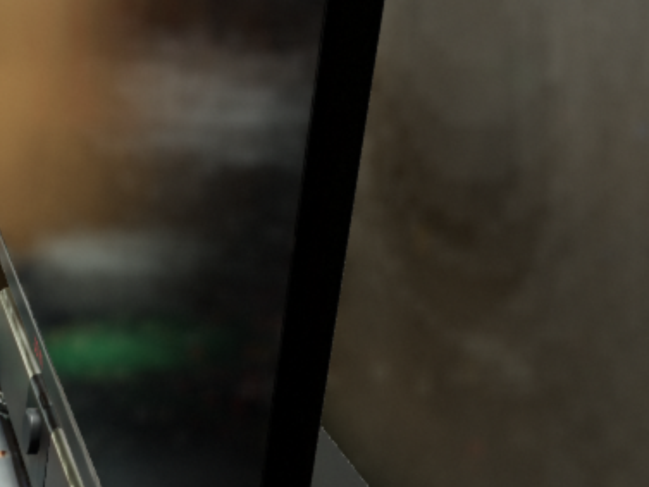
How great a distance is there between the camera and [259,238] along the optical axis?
33.0 centimetres

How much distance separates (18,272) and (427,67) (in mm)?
281

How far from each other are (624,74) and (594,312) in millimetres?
110

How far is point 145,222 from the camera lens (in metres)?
0.446

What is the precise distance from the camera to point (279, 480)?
0.327m

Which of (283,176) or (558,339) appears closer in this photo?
(283,176)

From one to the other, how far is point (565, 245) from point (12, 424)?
37.2cm

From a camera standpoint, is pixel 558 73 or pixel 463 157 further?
pixel 463 157

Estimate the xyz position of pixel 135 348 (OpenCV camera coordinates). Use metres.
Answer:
(-0.073, 0.040, 0.461)

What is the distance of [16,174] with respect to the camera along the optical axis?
75.2cm

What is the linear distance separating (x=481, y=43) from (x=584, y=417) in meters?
0.220

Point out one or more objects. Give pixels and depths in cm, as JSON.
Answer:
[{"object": "black monitor", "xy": [188, 155], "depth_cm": 39.4}]

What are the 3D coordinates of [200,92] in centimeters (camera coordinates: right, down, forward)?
(-3.9, -4.7, 38.1)

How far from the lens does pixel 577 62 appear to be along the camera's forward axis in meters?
0.607

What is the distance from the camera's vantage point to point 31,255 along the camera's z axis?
696mm

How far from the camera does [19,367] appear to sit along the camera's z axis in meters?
0.749

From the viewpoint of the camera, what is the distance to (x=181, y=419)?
1.315ft

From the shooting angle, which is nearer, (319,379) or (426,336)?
(319,379)
